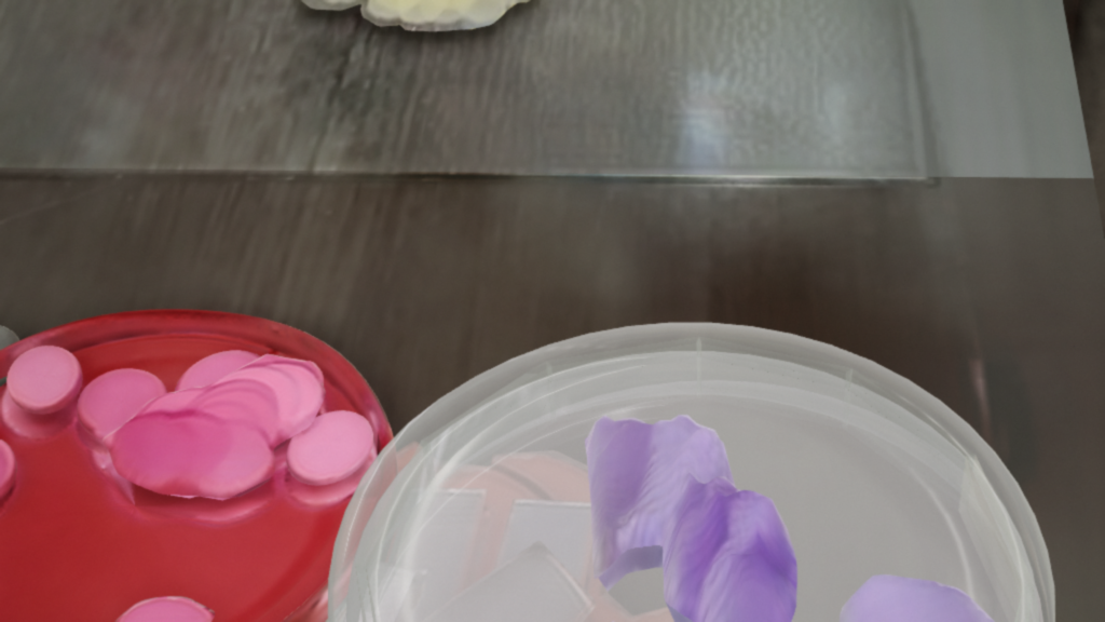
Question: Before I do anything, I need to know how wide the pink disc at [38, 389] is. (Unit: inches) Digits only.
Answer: 0.6

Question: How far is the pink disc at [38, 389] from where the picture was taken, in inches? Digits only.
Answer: 15.8

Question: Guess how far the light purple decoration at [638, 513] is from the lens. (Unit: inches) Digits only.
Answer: 10.2

